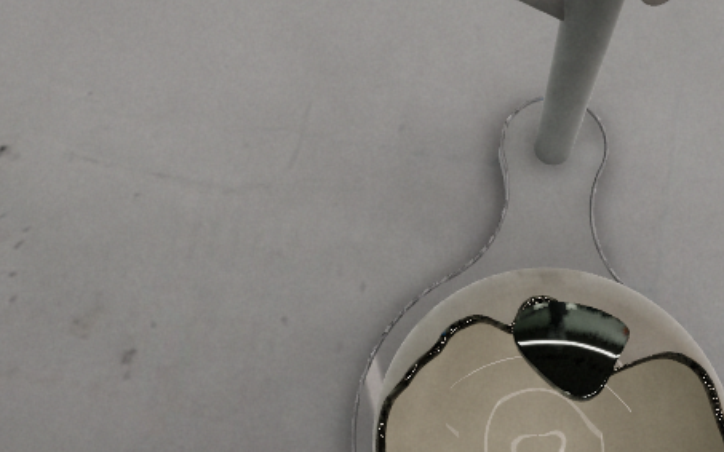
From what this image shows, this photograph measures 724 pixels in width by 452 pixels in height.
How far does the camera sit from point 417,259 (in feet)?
1.16

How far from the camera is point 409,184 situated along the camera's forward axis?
36.4 centimetres

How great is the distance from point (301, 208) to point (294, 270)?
35 mm

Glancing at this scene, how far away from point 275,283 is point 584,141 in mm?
180

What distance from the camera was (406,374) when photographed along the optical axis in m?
0.23

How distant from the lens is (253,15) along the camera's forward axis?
0.41m

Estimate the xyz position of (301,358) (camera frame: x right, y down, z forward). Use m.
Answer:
(-0.030, 0.069, 0.349)

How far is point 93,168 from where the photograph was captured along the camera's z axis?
0.40 m

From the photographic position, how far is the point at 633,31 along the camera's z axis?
366 mm

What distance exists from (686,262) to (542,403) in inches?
4.28

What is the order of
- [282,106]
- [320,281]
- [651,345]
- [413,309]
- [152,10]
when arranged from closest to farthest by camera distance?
[651,345] < [413,309] < [320,281] < [282,106] < [152,10]

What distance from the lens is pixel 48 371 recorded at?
370 millimetres

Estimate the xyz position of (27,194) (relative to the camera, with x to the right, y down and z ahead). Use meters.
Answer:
(-0.184, -0.017, 0.401)

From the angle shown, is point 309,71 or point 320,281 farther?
point 309,71

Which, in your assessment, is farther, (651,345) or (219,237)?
(219,237)

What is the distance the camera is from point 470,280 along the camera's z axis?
0.33 metres

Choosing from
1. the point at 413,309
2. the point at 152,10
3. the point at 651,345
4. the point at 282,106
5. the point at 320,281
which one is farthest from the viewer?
the point at 152,10

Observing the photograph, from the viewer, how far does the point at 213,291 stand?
36.7cm

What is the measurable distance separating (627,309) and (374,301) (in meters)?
0.16

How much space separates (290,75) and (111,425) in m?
0.21

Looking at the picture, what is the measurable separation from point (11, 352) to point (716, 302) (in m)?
0.37

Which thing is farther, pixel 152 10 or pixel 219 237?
pixel 152 10

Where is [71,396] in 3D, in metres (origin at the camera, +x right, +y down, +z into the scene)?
(-0.149, 0.089, 0.364)
